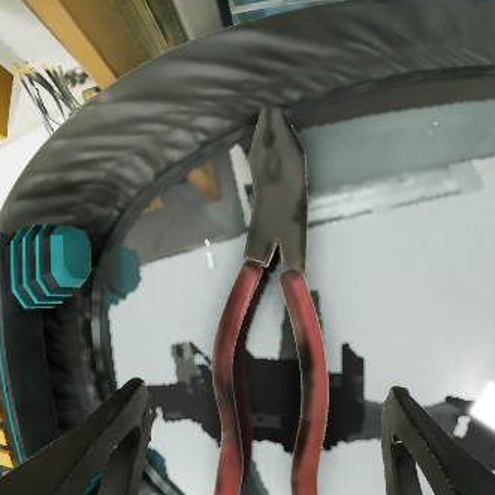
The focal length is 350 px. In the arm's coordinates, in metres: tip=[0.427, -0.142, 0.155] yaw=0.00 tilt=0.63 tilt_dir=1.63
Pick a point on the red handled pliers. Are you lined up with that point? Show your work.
Red handled pliers: pixel (269, 181)
Spot straight below the gripper: (274, 361)
Offset right in the image ≈ -0.004 m
Offset up in the image ≈ 0.082 m
Image right, in the arm's axes = (cos(yaw), sin(yaw)) = (cos(0.00), sin(0.00)) = (1.000, 0.000)
Image up, in the arm's axes = (-sin(yaw), cos(yaw)) = (0.000, 1.000)
Move = offset right × image right + offset up × image up = -0.004 × (1.000, 0.000) + 0.082 × (0.000, 1.000) = (-0.004, 0.082) m
Goal = tip + move = (0.427, -0.142) + (-0.004, 0.082) = (0.423, -0.060) m
Length of the move = √((-0.004)² + 0.082²) = 0.082 m
Lined up (within 0.02 m)? 0.082 ≥ 0.02, so no
